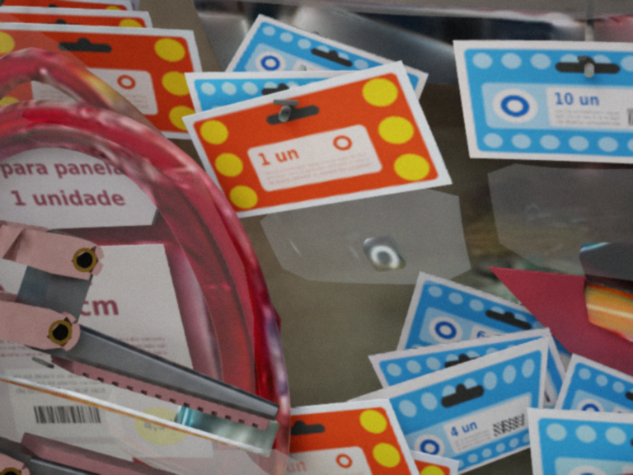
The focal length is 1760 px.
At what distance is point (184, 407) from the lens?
0.50 metres

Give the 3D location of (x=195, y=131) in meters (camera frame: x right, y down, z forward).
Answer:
(-0.048, -0.043, 0.706)

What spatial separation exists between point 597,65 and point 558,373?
156 mm

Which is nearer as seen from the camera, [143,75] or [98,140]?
[98,140]

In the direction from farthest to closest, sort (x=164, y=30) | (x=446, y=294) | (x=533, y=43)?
1. (x=446, y=294)
2. (x=164, y=30)
3. (x=533, y=43)

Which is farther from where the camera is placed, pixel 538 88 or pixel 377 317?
pixel 377 317

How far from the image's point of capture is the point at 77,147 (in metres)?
0.69

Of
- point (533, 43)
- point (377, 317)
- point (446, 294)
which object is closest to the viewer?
point (533, 43)

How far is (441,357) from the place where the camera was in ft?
2.55

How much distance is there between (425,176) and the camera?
692mm

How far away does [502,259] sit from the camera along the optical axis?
0.90 meters

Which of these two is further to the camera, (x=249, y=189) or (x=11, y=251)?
(x=249, y=189)

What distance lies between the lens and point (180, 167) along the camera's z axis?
68.5 centimetres

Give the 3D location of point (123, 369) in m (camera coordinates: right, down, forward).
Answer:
(-0.048, 0.033, 0.438)

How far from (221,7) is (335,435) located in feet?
0.63

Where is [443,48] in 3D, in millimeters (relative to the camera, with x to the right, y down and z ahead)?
(54, -81, 753)

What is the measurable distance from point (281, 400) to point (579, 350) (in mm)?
136

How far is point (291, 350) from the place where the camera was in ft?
3.10

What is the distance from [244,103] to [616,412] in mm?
215

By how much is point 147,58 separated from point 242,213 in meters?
0.08

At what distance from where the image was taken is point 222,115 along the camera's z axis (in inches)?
27.56

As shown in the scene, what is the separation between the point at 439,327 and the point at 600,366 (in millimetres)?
83

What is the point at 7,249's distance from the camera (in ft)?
1.37
